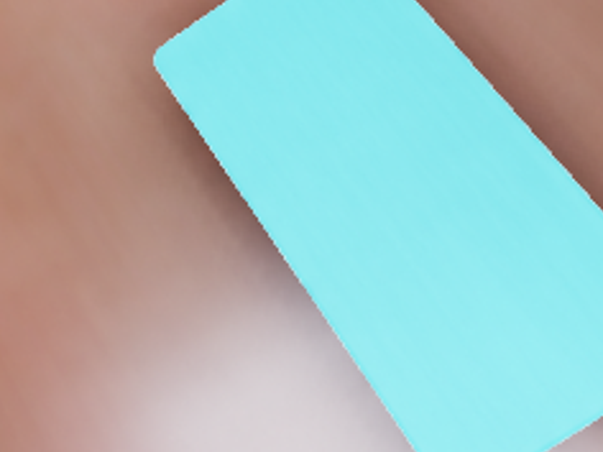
By my estimate, the turquoise block at (290, 77) is 3 inches from the camera.
By my estimate, point (374, 402) is 3 inches from the camera.
By my estimate, point (21, 284) is 4 inches from the camera.
By my estimate, point (307, 42) is 3 inches from the camera.
By my estimate, point (548, 190) is 3 inches from the camera.
By my estimate, point (236, 384) is 4 inches from the camera.
Looking through the camera, point (586, 95) is about 4 inches away.
